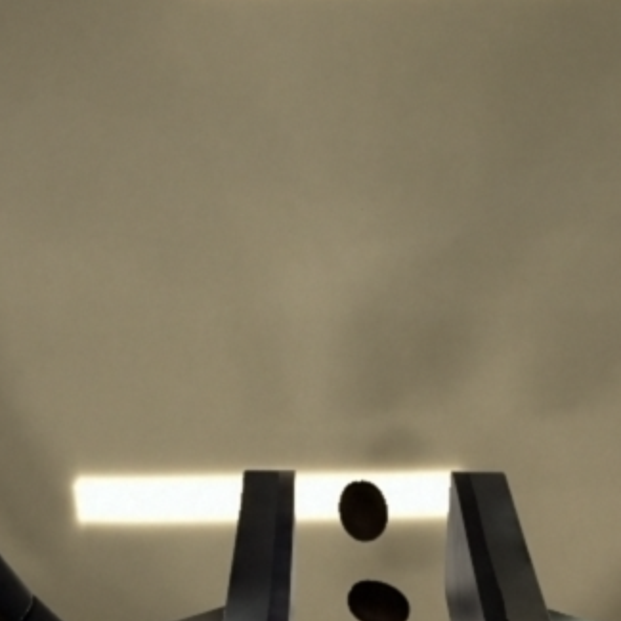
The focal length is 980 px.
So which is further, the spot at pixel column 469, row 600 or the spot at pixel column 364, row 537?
The spot at pixel column 364, row 537.
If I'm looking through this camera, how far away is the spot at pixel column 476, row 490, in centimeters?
13.0 cm.
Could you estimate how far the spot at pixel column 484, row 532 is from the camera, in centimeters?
12.3 cm.
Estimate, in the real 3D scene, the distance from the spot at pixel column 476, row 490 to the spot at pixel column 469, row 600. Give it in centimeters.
1.5 cm.
